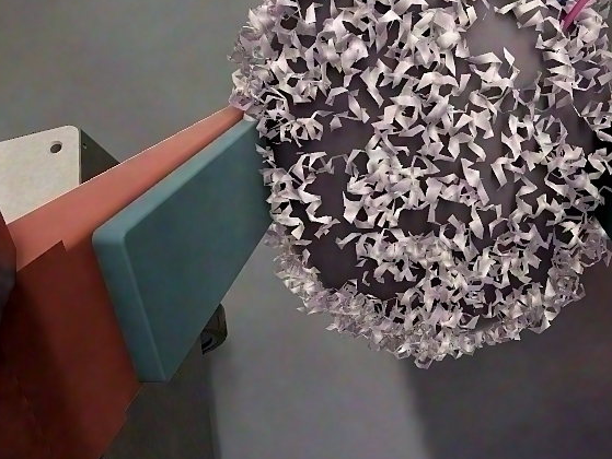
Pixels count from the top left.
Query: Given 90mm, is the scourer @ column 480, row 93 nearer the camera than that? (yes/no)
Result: Yes
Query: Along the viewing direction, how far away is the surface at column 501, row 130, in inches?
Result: 2.9in
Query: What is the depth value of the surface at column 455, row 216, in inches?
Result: 3.2in
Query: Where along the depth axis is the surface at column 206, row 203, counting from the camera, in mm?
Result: 71mm
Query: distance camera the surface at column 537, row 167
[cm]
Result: 7.5cm
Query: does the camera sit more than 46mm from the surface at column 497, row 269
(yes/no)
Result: Yes
